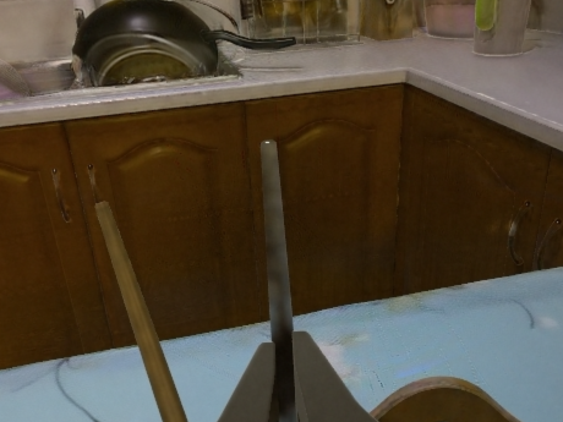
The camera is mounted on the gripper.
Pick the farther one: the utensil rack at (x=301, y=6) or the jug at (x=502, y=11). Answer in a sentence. Comparing the jug at (x=502, y=11) and the utensil rack at (x=301, y=6), the more distant object is the utensil rack.
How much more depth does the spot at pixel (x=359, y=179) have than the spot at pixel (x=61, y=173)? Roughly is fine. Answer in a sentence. Relative to the camera, the spot at pixel (x=359, y=179) is deeper than the spot at pixel (x=61, y=173) by 18 cm.
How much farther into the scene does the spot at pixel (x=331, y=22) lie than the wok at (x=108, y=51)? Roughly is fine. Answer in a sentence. Subtracting the depth of the wok at (x=108, y=51) from that of the spot at pixel (x=331, y=22) gives 37 cm.
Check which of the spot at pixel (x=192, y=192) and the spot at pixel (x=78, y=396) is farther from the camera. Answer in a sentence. Measured from the camera, the farther of the spot at pixel (x=192, y=192) and the spot at pixel (x=78, y=396) is the spot at pixel (x=192, y=192).
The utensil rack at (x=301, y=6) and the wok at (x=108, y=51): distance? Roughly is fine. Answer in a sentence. distance from the utensil rack at (x=301, y=6) to the wok at (x=108, y=51) is roughly 57 cm
